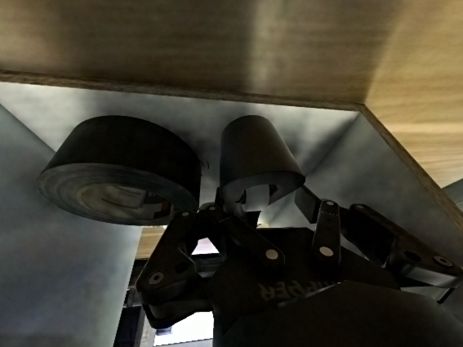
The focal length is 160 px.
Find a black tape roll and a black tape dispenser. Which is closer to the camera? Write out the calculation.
Black tape roll: pixel (144, 184), depth ≈ 12.5 cm
Black tape dispenser: pixel (244, 166), depth ≈ 9.6 cm
Depths: 9.6 < 12.5
Closer: black tape dispenser
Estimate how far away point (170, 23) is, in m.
0.099
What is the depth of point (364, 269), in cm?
7.1
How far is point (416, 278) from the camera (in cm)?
7.1
